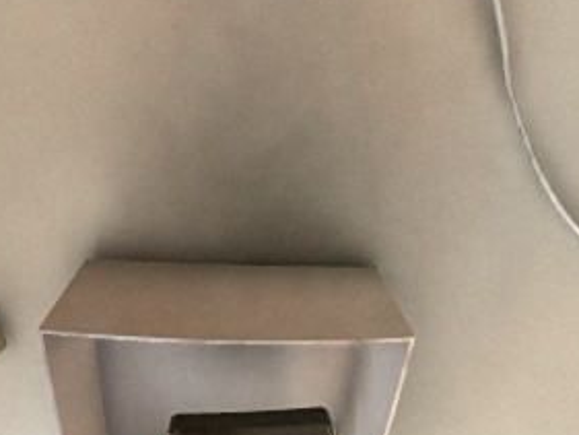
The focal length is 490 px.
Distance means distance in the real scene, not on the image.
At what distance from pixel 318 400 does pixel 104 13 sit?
0.584ft

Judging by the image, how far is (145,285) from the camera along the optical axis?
160 mm

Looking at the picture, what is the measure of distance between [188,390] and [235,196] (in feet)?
0.29

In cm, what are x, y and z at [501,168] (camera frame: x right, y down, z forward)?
(8.3, -1.9, 17.7)

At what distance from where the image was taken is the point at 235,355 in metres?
0.19

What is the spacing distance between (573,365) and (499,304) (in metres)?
0.07

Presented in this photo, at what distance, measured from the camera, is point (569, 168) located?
17.9cm

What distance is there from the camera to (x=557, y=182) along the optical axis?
0.593ft

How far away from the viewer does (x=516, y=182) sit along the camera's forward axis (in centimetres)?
17.9

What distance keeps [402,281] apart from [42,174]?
0.14m

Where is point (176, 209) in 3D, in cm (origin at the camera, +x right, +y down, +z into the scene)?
(-4.1, -0.3, 17.2)

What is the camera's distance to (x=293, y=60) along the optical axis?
15.8 centimetres

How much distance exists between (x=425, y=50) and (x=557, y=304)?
0.13 meters

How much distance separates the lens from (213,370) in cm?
19.5

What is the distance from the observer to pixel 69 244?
0.570 feet

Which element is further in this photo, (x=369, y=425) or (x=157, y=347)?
(x=157, y=347)

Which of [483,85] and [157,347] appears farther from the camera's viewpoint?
[157,347]

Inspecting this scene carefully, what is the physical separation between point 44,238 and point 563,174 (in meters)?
0.21

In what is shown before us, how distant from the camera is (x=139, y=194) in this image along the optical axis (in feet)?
0.56

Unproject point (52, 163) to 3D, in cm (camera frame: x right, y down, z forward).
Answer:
(-8.7, -1.9, 16.3)
